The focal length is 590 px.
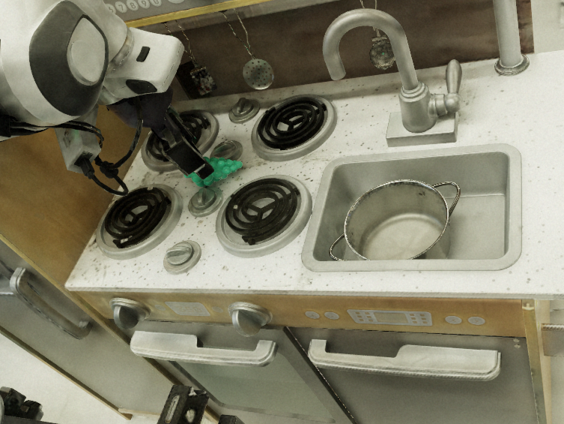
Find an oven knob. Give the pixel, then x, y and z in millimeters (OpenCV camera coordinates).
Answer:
(124, 319), at (-216, 148, 822)

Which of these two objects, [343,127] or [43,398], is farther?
[43,398]

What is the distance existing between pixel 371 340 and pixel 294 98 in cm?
38.6

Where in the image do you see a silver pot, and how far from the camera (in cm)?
(418,227), 75.8 cm

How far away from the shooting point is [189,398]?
424 millimetres

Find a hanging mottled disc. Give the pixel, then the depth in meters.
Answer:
(386, 56), 0.787 meters

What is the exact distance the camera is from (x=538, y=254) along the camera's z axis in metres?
0.59

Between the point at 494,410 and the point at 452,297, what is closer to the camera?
the point at 452,297

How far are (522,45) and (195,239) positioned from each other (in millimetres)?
519

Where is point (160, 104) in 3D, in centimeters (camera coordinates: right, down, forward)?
(-14.3, -12.6, 70.2)

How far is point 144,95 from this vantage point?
0.68 meters

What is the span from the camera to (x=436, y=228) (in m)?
0.75

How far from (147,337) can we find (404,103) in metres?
0.51

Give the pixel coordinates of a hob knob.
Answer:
(180,249)

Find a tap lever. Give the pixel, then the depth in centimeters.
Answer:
[452, 78], 73.2 centimeters

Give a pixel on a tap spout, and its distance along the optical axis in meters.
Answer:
(359, 19), 0.652 meters

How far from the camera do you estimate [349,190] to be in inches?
31.95

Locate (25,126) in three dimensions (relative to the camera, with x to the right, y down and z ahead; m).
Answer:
(-0.237, -0.079, 0.559)

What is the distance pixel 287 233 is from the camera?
0.73 meters

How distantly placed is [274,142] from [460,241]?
298 millimetres

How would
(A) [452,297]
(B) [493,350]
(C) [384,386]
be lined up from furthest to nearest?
1. (C) [384,386]
2. (B) [493,350]
3. (A) [452,297]

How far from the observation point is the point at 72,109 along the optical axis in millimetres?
548

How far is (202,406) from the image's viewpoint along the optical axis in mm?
440
